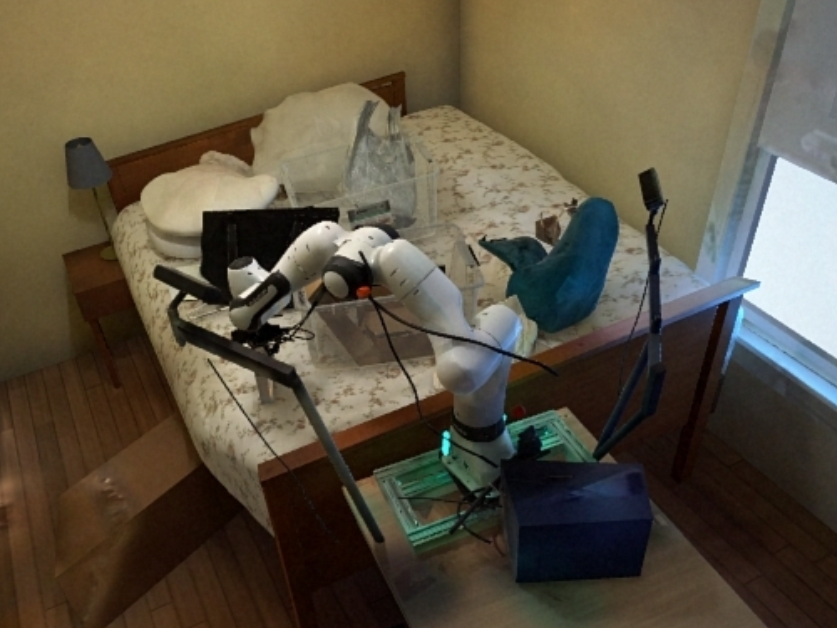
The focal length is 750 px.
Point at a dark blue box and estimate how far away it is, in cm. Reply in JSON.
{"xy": [576, 516], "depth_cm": 152.8}
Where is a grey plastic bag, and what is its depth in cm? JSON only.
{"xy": [362, 159], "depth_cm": 280.9}
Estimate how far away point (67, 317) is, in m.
3.55
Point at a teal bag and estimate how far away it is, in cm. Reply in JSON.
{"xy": [571, 278], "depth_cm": 218.2}
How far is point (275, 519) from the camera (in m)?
1.92
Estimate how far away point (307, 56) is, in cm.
332.7
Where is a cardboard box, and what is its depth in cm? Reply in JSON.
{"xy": [119, 536], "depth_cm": 240.2}
